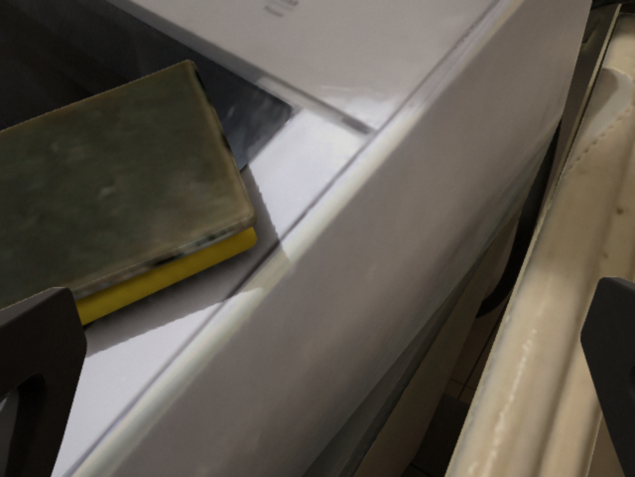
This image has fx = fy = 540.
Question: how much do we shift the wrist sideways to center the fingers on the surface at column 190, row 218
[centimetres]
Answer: Left by 4.2cm.

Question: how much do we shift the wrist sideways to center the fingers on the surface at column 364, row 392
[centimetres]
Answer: Right by 2.5cm.

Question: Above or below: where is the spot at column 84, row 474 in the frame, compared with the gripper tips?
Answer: Below.

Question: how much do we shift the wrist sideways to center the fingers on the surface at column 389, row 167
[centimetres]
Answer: Right by 2.5cm.

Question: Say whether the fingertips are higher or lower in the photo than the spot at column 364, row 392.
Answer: Higher.

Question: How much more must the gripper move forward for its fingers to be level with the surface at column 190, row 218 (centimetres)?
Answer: About 7.2cm.

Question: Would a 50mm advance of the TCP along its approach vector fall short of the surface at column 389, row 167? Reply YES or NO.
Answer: YES.

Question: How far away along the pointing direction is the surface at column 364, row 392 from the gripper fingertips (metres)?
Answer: About 0.145m.

